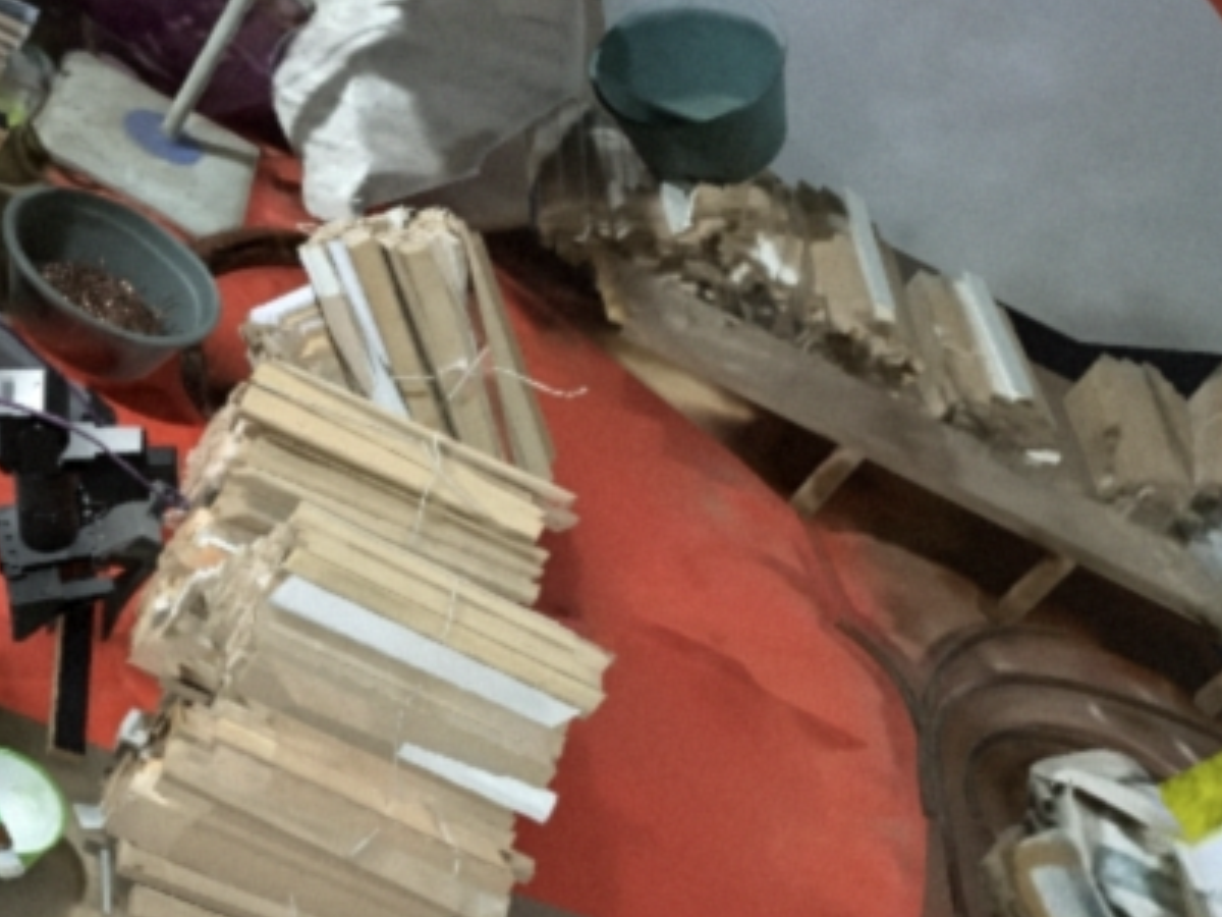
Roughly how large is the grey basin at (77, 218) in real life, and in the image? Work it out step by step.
Real size ≈ 29.2 cm
Opposite edges: (3, 221), (188, 345)
Size in the image = √((188 − 3)² + (345 − 221)²) = 223 px
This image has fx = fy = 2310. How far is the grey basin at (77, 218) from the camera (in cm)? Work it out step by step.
Distance from the camera = focal length × real size ÷ size in the image = 2310 × 29.2 ÷ 223 = 302.5 cm
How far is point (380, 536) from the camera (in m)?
2.822
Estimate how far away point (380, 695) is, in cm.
262.5
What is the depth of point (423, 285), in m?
3.156
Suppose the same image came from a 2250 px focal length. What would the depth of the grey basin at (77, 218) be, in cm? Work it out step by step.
Distance from the camera = focal length × real size ÷ size in the image = 2250 × 29.2 ÷ 223 = 294.6 cm
